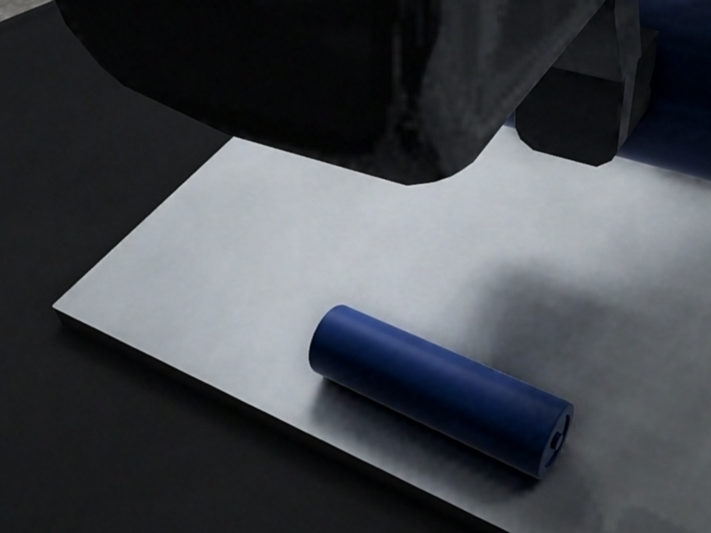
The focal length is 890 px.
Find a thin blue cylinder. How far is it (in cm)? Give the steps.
Location: (360, 365)
Edge pixels: (315, 331), (564, 444)
Apparent size = √((564 - 315)² + (444 - 331)²) = 273 px
Physical size ≈ 5.1 cm
Distance from the camera = focal length × physical size / apparent size = 890 × 5.1 / 273 = 16.6 cm
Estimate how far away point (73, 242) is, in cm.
22.8
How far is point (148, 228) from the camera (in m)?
0.219
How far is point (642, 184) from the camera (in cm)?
20.9
